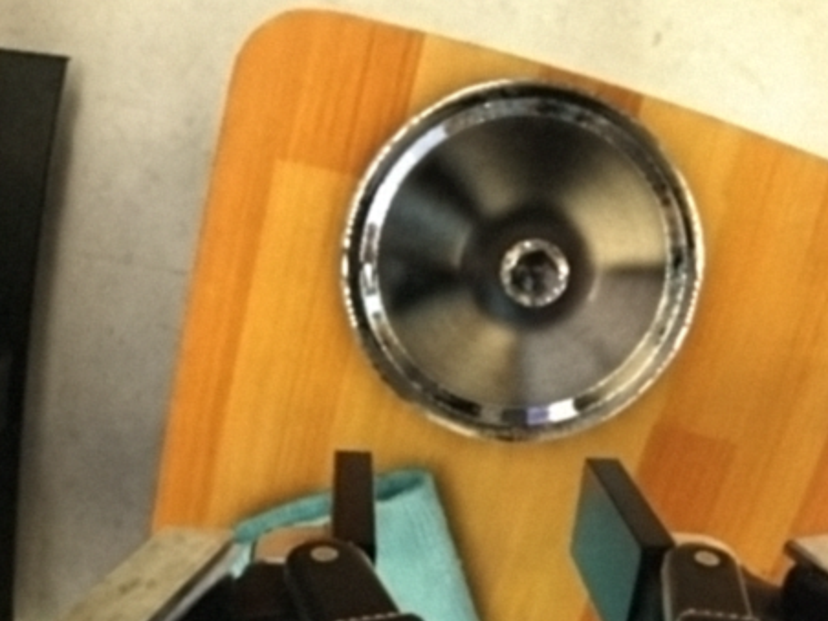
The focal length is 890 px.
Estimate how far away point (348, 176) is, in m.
0.225
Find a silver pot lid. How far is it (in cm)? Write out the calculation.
Position in the image: (491, 277)
Edges: (522, 79), (522, 441)
Size in pixels = 441 - 79 = 362 px
True size ≈ 9.8 cm
Distance from the camera = focal length * true size / size in pixels = 890 * 9.8 / 362 = 24.1 cm
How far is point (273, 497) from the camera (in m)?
0.257
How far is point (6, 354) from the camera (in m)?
0.773
